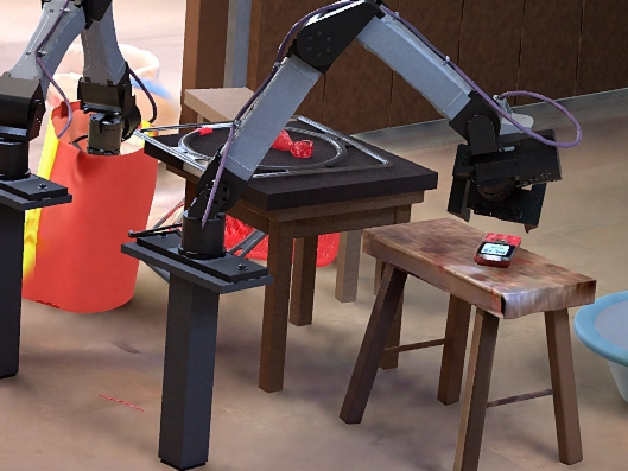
(1) Any idea how far the wooden stool seen at (x=501, y=294) is from the red mobile phone seen at (x=498, y=254) in m?
Solution: 0.13
(2) How much depth separates point (x=385, y=405) from point (x=348, y=72) in m?
Solution: 1.49
(3) I want to know how far the wooden stool seen at (x=501, y=294) is from the camera. (Unit: m)
Solution: 3.98
(4) Taking depth into account, what's the distance between point (x=385, y=405) and point (x=611, y=368) in m?
Solution: 0.37
(5) If you measured straight from point (x=394, y=145) to point (x=220, y=152) with a ruler, what would you get in m?
Solution: 1.99
(6) Quick one: depth of the red mobile phone seen at (x=498, y=254) in m?
Solution: 4.09
(7) What is the depth value of point (x=611, y=368) in m?
Solution: 4.42
